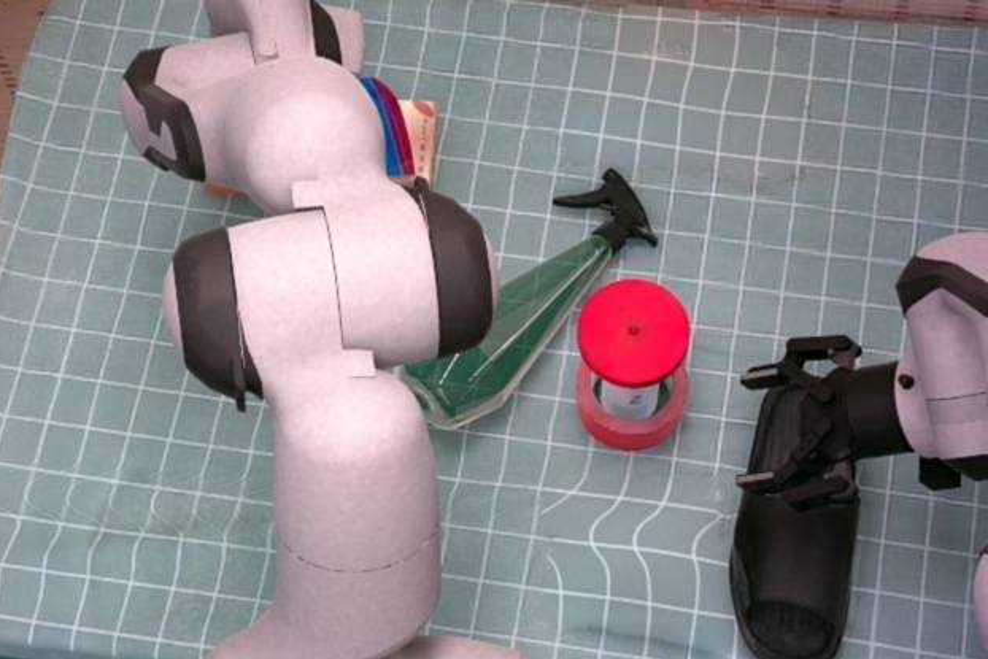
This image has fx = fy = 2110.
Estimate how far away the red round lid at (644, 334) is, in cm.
179.5
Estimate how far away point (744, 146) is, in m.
2.057
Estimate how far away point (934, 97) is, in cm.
206.2
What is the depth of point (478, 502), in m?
1.939
